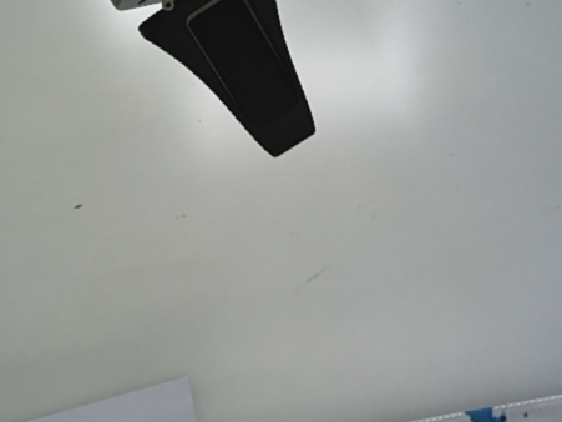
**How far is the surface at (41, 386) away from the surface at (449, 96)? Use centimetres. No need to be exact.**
36 centimeters

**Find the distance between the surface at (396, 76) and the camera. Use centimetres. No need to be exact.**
52 centimeters

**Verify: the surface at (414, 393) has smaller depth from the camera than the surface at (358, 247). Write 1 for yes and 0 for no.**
1

